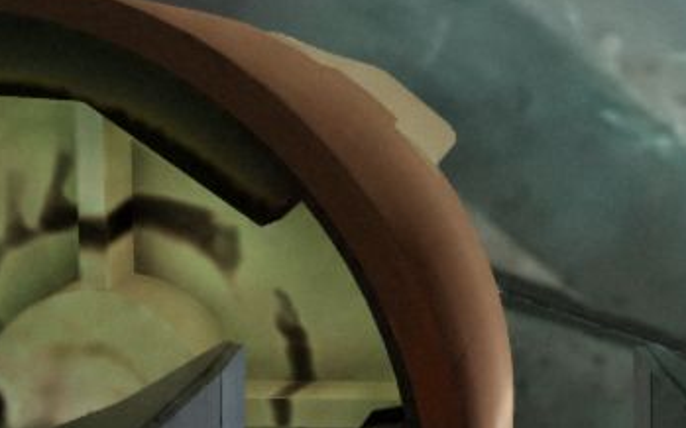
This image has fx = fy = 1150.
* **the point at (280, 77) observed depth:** 5.9in
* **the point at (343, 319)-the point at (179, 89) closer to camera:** the point at (179, 89)
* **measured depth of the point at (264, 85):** 5.5in
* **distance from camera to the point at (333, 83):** 7.0in
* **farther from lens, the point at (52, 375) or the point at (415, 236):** the point at (52, 375)
